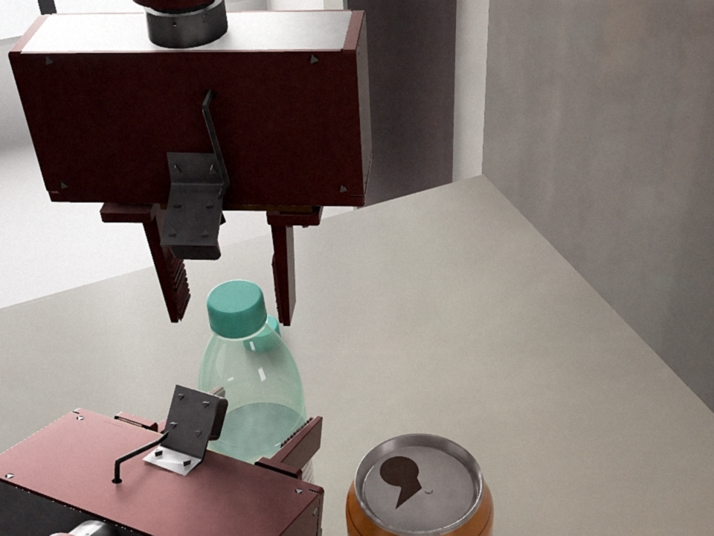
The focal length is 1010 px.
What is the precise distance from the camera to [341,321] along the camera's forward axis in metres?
0.880

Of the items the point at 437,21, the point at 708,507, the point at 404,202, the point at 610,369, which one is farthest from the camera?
the point at 437,21

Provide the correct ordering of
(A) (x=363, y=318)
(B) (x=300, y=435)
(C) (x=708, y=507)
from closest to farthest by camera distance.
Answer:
(B) (x=300, y=435)
(C) (x=708, y=507)
(A) (x=363, y=318)

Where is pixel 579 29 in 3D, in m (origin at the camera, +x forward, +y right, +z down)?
(1.079, 0.236, -0.253)

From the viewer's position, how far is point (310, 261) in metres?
0.951

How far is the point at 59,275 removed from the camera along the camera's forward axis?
224.7 centimetres

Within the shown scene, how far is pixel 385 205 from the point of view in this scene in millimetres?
1019

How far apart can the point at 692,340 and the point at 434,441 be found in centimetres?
109.6

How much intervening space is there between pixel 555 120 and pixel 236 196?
0.718 metres

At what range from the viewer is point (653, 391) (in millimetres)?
793

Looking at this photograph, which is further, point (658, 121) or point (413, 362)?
point (658, 121)

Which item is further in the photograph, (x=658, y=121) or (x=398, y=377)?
(x=658, y=121)

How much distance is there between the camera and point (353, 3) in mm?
1135

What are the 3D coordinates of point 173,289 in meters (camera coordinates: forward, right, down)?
(0.552, -0.101, 0.012)

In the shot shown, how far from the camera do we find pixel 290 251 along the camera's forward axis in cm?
53.8

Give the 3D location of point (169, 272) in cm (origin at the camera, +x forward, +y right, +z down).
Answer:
(54.4, -10.2, 0.3)

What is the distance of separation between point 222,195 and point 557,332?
44.7 cm

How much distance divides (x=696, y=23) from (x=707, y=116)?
5.15 inches

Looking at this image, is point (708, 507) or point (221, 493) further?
point (708, 507)

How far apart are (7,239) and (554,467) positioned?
191.4 centimetres

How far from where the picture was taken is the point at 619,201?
4.084 feet

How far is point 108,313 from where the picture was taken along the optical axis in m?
0.905

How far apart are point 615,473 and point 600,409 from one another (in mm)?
63
